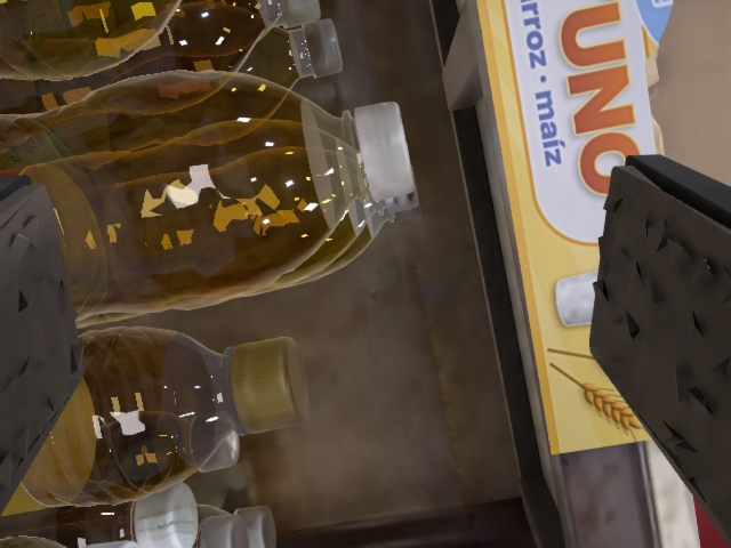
Say which is more distant from the camera: the spot at column 286, row 351 or the spot at column 602, row 174.
The spot at column 286, row 351.
how far away is the spot at column 593, row 49 from the spot at column 602, row 174
Roughly is fine.
Around 0.03 metres.
How far is the spot at column 627, row 93 from me, looking through this camera? Roughly is fine.
Around 0.18 metres.
Compute the depth of the spot at column 593, row 49 in camera coordinates. Roughly is fine.
Around 0.18 metres.
What's the depth to the spot at column 631, row 129? Roughly is fine.
Around 0.18 metres.
